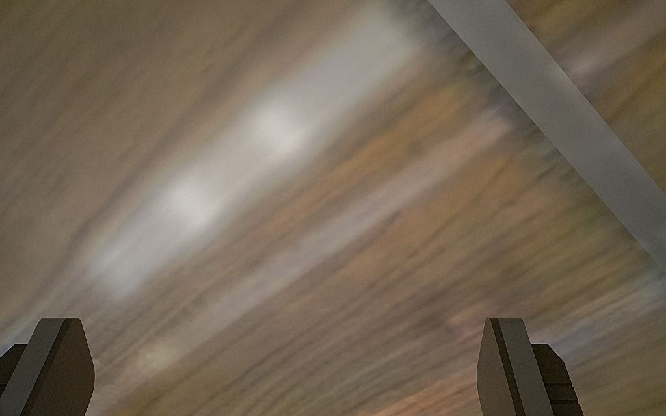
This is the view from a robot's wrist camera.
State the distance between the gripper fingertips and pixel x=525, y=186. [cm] 11.2 cm
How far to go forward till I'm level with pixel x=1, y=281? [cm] 11.6 cm
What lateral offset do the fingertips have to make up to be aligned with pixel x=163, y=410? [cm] 7.1 cm left
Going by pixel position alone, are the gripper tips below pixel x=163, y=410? no
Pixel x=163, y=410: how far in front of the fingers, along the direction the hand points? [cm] 10.7 cm
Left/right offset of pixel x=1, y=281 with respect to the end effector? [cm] 13.3 cm left
